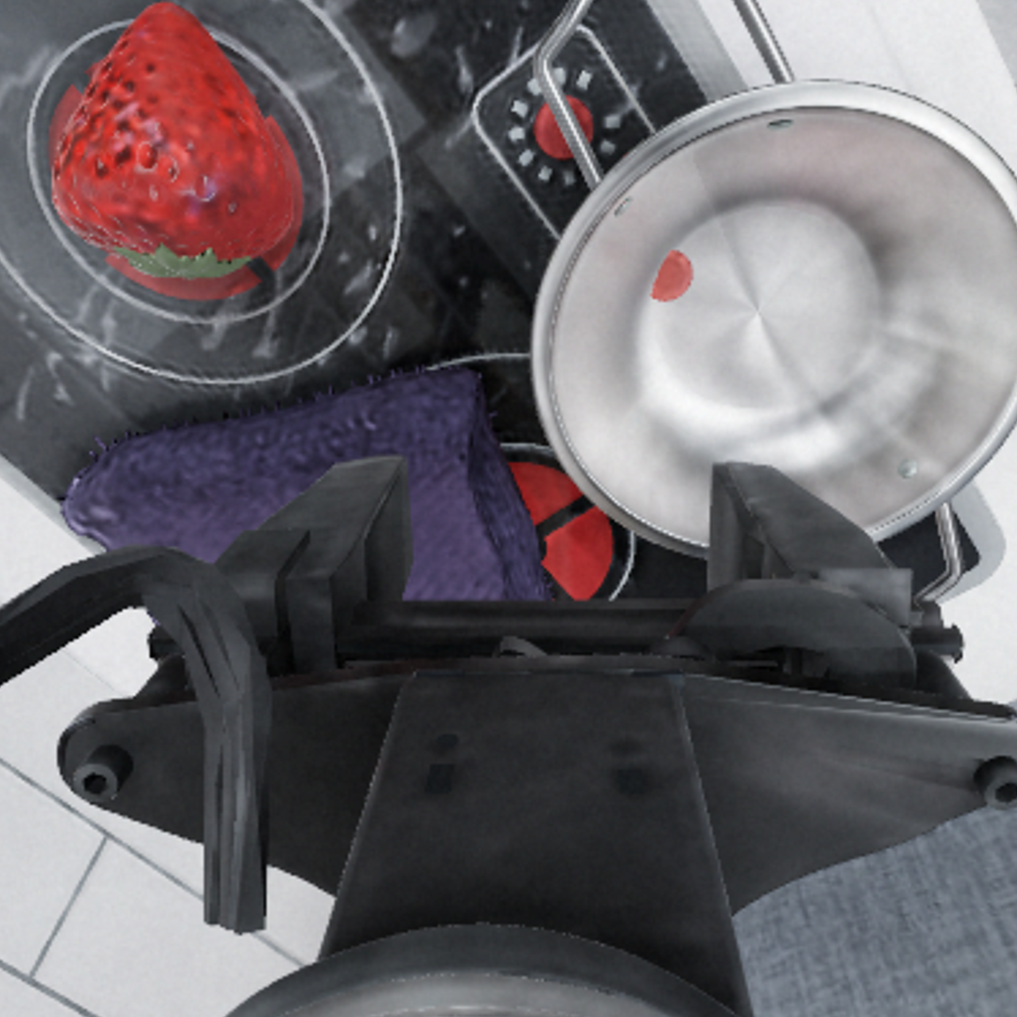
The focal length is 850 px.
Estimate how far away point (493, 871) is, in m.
0.062
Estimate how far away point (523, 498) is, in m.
0.212
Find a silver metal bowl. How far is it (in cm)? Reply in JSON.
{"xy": [904, 363], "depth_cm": 18.7}
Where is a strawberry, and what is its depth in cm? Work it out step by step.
Pixel: (159, 161)
Edges: (68, 228), (252, 97)
Size in pixels = sqrt((252 - 68)^2 + (228 - 97)^2) = 226 px
Actual size: about 3.9 cm
Depth = focal length * actual size / size in pixels = 850 * 3.9 / 226 = 14.7 cm
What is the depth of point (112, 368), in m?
0.195
